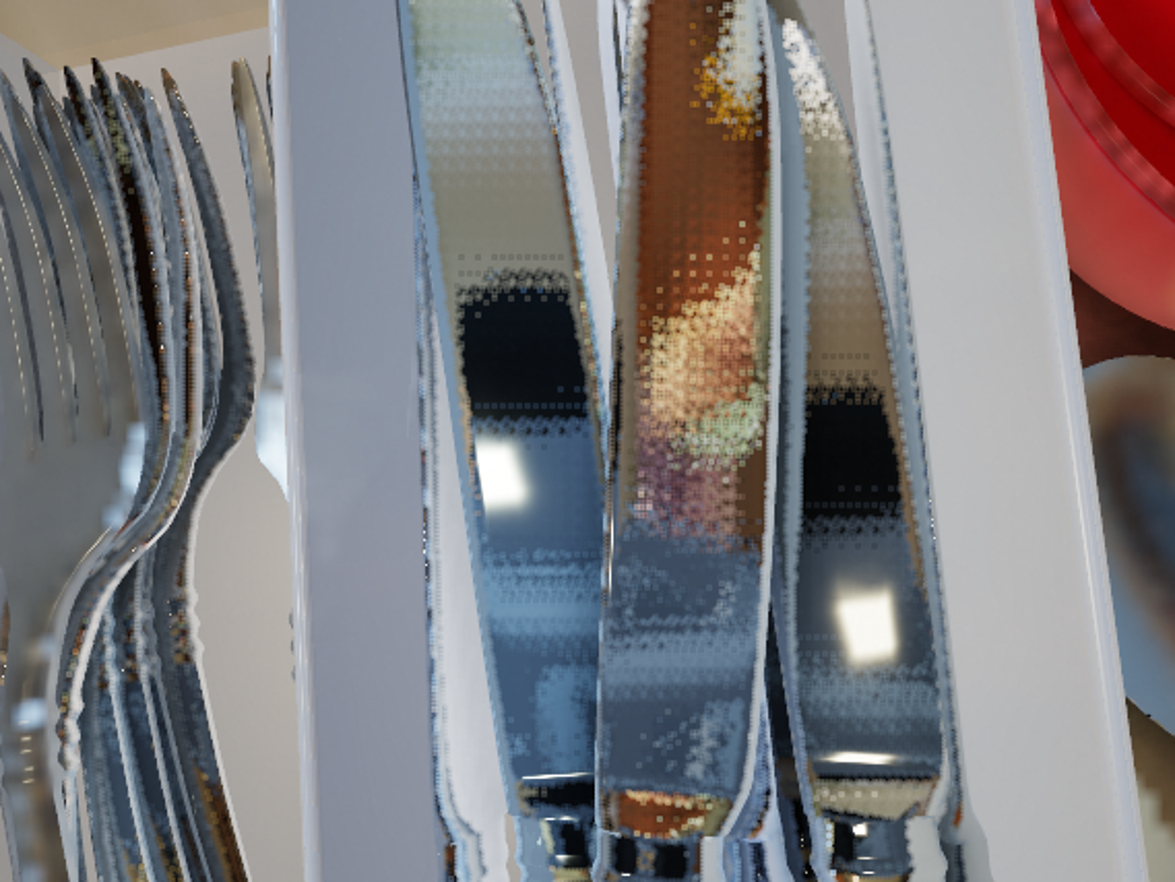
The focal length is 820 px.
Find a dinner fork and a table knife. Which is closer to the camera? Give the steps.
Dinner fork: at (201, 759), depth ≈ 11.7 cm
Table knife: at (682, 486), depth ≈ 9.4 cm
Depths: 9.4 < 11.7
Closer to the camera: table knife
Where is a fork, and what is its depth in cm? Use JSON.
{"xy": [71, 513], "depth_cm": 11.0}
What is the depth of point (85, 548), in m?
0.106
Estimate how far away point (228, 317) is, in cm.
13.1
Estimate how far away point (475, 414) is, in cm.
10.2
